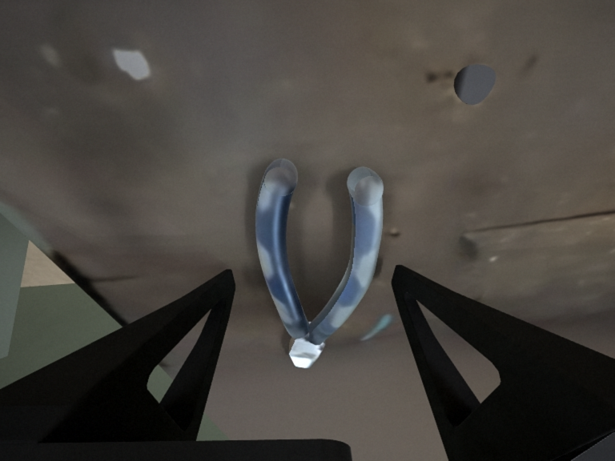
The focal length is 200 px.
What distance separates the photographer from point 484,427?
0.06 m

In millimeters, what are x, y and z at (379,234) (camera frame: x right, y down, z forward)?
(33, 2, 94)

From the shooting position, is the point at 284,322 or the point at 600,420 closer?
the point at 600,420

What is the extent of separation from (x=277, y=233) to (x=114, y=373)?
0.06 metres

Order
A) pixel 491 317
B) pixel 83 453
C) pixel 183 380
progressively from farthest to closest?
pixel 183 380 > pixel 491 317 > pixel 83 453

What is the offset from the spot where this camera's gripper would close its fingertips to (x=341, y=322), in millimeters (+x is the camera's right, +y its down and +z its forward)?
(17, 29, 7)

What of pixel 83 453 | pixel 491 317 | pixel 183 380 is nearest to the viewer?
pixel 83 453

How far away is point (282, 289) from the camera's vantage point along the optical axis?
108mm

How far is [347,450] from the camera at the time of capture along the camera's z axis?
1.35 inches

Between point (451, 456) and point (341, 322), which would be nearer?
point (451, 456)

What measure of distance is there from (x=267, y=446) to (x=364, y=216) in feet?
0.25

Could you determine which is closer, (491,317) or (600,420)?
(600,420)

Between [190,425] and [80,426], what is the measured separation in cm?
4.9

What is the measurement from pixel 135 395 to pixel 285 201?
73 millimetres

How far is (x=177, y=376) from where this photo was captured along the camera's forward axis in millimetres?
84

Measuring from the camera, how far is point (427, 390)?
3.33 inches

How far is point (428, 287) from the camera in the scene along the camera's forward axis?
3.20 inches

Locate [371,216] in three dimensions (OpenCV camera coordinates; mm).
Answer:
(28, -6, 87)

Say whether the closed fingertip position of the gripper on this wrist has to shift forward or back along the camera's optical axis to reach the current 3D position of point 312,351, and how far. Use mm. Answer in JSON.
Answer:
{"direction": "forward", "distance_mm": 31}

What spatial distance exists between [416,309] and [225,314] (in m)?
0.09

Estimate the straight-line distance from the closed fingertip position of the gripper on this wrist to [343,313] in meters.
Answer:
0.03

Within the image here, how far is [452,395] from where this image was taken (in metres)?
0.08

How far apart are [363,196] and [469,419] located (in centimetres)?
8.0

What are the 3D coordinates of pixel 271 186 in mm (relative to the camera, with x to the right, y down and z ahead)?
(-14, -17, 80)

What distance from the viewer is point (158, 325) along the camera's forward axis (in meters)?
0.06

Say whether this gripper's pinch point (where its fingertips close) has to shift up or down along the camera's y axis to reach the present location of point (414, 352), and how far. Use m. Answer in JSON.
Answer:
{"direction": "down", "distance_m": 0.030}

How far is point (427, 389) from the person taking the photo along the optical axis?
8.5cm
